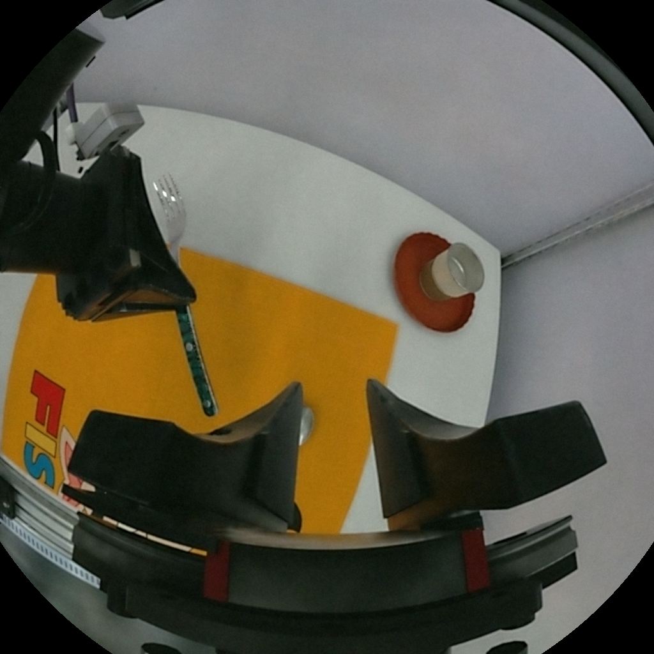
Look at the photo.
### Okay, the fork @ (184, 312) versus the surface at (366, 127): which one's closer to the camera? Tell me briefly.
The fork @ (184, 312), it seems.

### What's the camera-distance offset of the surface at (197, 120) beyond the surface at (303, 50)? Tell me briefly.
The surface at (197, 120) is 117 mm farther back.

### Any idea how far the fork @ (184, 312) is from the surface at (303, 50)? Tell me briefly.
Straight line: 395 mm.

